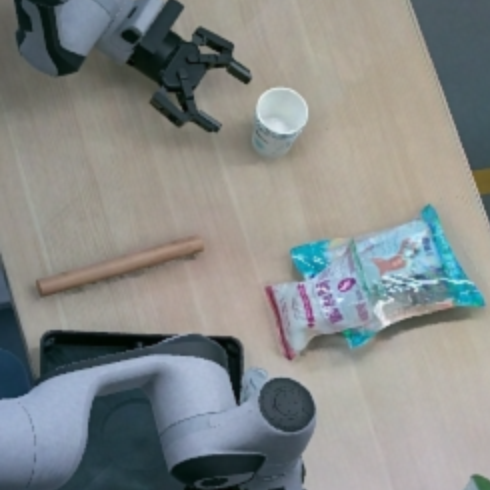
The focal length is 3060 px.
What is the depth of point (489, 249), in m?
4.411
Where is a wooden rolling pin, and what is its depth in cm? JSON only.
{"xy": [167, 249], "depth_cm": 426.6}
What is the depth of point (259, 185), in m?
4.371
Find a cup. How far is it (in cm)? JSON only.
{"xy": [267, 143], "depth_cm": 434.3}
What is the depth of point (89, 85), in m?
4.377
